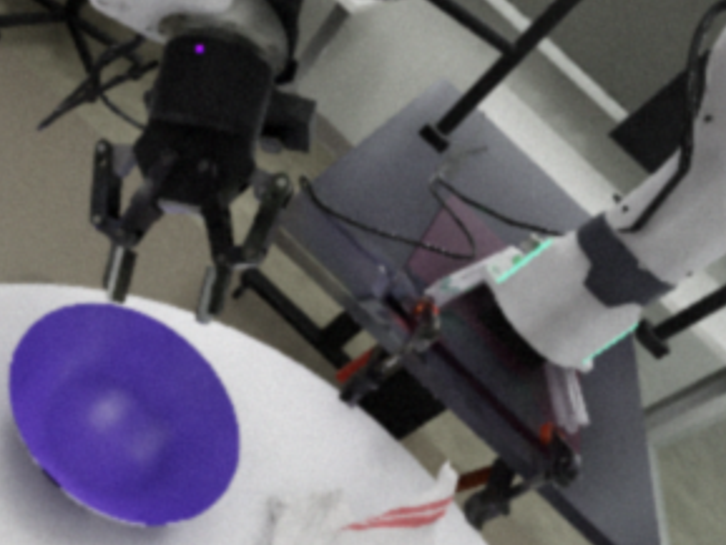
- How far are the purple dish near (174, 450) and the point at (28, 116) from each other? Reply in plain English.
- Best guess: 177.1 cm.
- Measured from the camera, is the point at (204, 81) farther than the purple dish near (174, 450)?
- no
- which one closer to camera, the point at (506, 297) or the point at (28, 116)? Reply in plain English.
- It's the point at (506, 297).
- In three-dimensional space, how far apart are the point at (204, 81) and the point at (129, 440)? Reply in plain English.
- That's roughly 28.9 cm.
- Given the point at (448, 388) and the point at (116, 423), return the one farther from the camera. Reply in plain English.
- The point at (448, 388) is further away.
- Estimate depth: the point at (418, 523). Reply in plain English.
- I'd say 49.8 cm.
